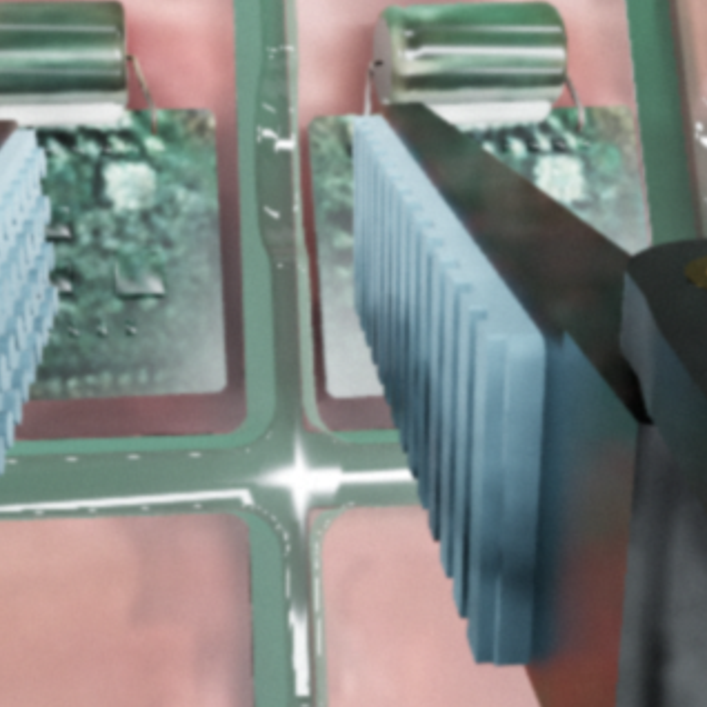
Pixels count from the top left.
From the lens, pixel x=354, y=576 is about 168 mm away.
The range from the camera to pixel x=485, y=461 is 65 mm.
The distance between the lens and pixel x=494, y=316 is 64 mm.
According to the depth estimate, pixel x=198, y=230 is 160 mm from the camera.
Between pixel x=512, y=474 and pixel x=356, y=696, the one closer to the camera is pixel x=512, y=474.
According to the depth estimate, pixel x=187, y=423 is 165 mm from the camera.
